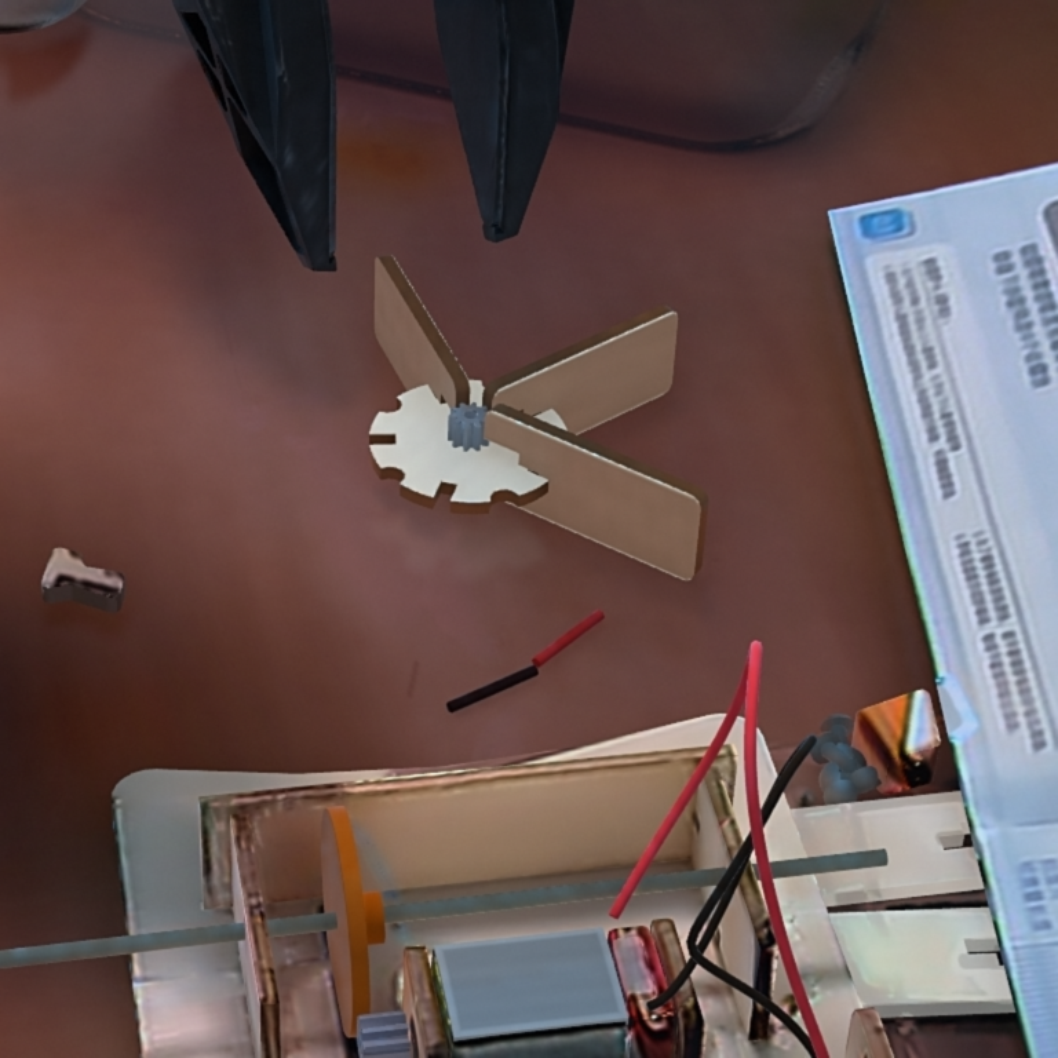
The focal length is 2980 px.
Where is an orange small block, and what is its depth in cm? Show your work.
Pixel: (879, 732)
Edges: (884, 701), (913, 787)
Apparent size = √((913 − 884)² + (787 − 701)²) = 91 px
True size ≈ 1.2 cm
Depth = focal length × true size / apparent size = 2980 × 1.2 / 91 = 39.3 cm
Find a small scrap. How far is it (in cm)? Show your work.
Pixel: (76, 586)
Edges: (44, 573), (125, 586)
Apparent size = √((125 − 44)² + (586 − 573)²) = 82 px
True size ≈ 1.1 cm
Depth = focal length × true size / apparent size = 2980 × 1.1 / 82 = 40.0 cm
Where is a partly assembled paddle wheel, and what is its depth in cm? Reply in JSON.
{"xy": [434, 448], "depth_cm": 42.0}
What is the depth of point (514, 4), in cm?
41.0
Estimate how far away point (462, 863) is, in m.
0.36
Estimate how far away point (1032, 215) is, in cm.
46.5
